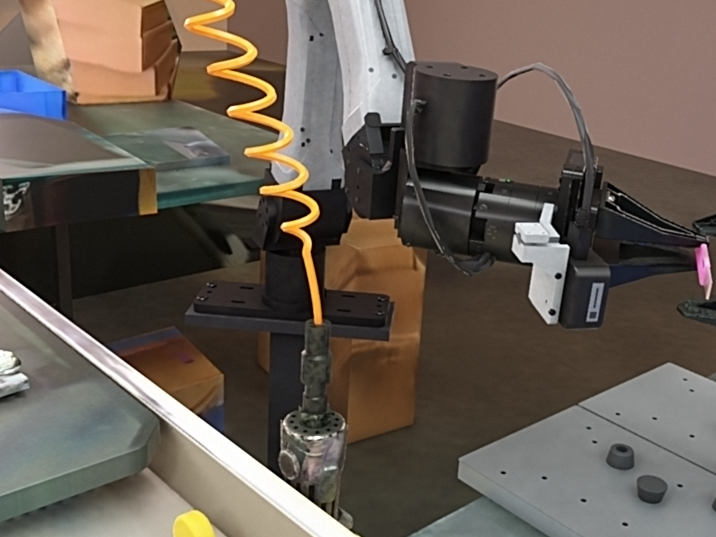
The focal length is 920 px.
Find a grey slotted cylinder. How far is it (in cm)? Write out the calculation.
Pixel: (316, 450)
Edges: (287, 415), (344, 421)
Apparent span = sqrt((344 - 287)**2 + (421 - 415)**2) = 57 px
Real span ~ 4.5 cm
Distance = focal length * real span / apparent span = 920 * 4.5 / 57 = 72.6 cm
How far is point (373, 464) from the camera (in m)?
2.097
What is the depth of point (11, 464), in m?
0.682
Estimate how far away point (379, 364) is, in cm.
216.4
